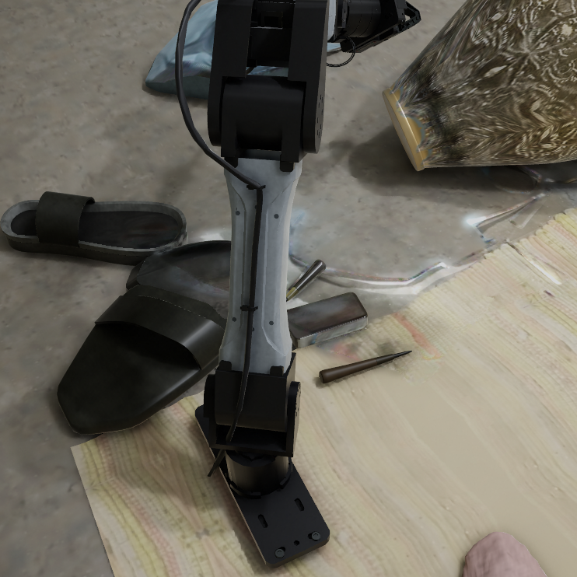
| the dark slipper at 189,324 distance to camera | 92.9 cm |
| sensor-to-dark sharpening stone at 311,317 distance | 98.1 cm |
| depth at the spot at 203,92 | 130.0 cm |
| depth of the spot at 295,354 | 79.1 cm |
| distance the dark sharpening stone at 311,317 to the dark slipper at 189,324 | 14.9 cm |
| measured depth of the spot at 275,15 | 69.3 cm |
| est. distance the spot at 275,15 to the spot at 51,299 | 51.3 cm |
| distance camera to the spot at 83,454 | 88.5 cm |
